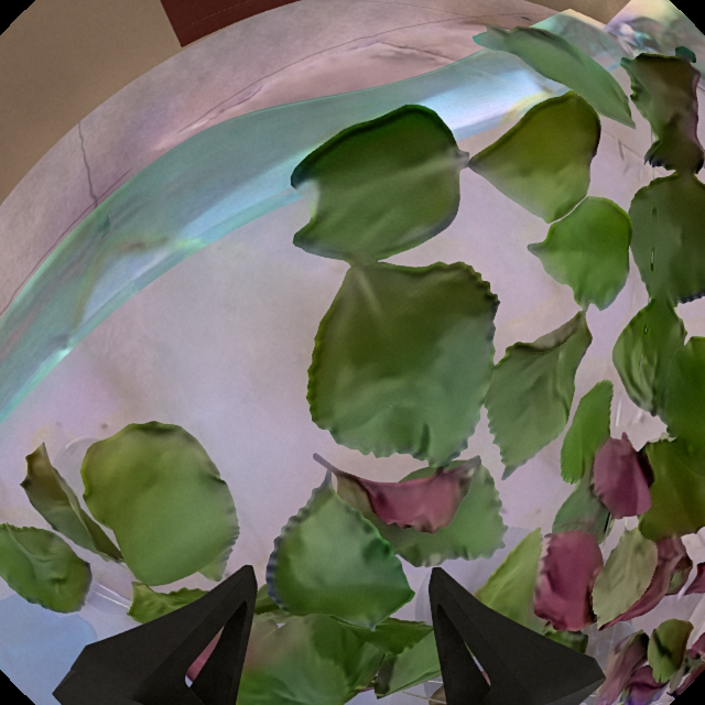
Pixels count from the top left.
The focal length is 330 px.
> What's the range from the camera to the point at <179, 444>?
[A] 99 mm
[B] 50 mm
A
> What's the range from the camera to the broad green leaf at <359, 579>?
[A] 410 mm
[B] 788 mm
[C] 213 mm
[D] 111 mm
D
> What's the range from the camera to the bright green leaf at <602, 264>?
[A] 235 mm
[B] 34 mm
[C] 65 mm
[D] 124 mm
D
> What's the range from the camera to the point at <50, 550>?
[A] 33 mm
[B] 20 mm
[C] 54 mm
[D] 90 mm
D
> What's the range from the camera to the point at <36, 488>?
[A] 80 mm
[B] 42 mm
A
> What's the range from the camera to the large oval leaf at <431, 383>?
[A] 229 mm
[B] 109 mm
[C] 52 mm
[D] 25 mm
B
